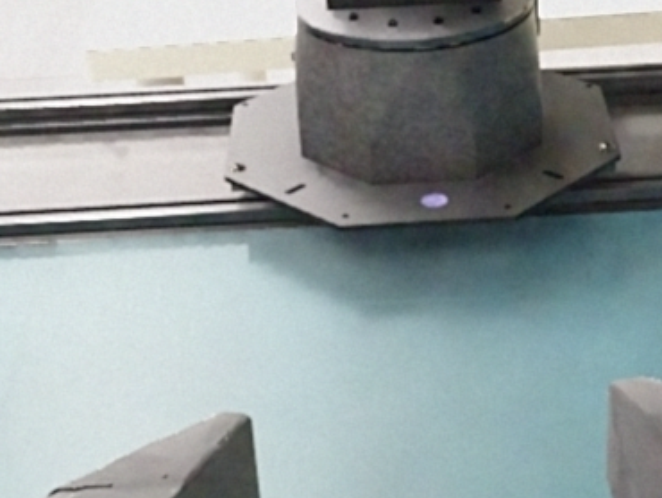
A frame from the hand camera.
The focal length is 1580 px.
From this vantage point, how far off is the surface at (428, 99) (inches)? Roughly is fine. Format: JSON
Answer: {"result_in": 30}
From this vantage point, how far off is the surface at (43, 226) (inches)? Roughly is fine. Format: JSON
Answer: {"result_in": 33}
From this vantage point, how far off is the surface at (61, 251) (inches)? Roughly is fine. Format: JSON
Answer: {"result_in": 33}
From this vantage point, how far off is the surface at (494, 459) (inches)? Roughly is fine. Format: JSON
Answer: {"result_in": 26}
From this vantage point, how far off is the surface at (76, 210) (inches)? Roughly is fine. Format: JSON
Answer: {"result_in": 33}
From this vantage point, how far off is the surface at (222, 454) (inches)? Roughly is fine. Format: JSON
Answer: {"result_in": 6}
